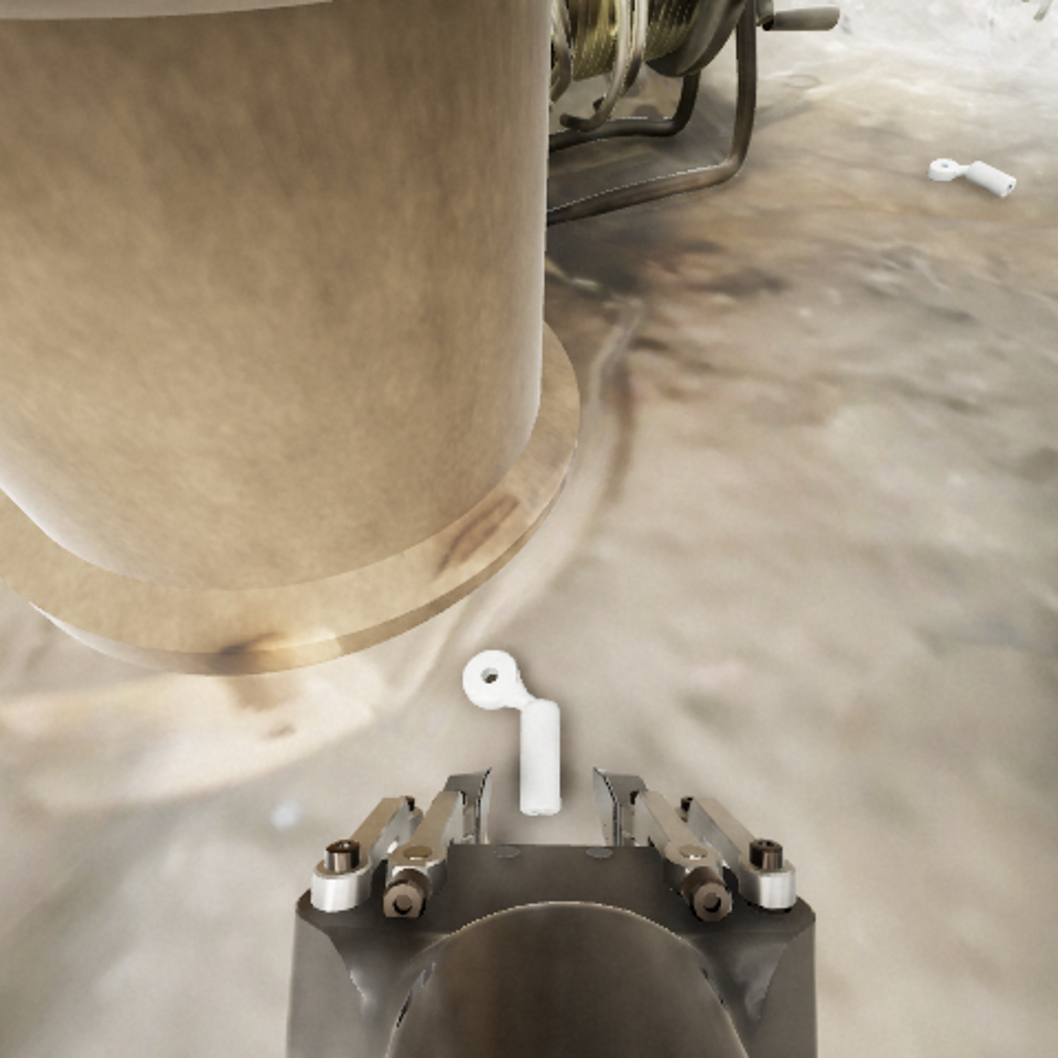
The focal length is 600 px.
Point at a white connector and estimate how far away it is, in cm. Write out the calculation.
Position in the image: (538, 735)
Edge pixels: (488, 650), (559, 802)
Span in the image = √((559 - 488)² + (802 - 650)²) = 168 px
Physical span ≈ 6.5 cm
Distance = focal length × physical span / span in the image = 600 × 6.5 / 168 = 23.2 cm
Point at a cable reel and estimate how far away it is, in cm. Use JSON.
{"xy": [580, 49], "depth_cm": 42.7}
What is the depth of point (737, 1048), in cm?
6.8
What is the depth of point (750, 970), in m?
0.094
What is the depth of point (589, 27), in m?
0.415
